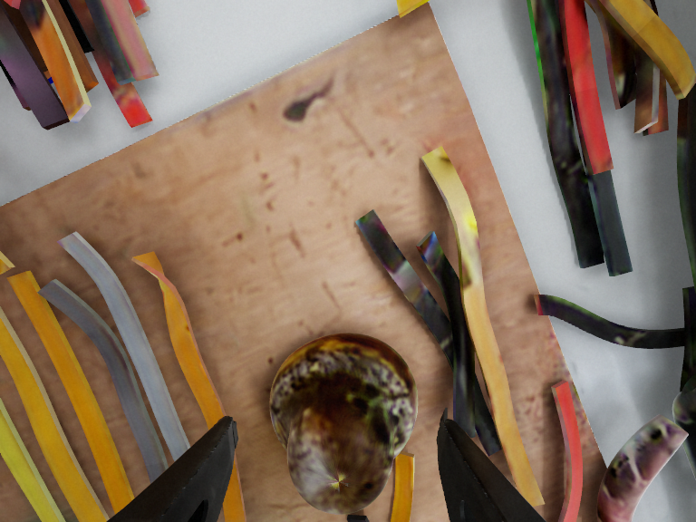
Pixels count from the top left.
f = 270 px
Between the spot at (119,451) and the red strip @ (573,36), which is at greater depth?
spot at (119,451)
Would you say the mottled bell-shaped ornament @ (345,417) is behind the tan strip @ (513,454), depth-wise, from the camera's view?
No.
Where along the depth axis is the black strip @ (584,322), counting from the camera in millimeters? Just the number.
122
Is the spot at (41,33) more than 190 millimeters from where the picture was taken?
No.
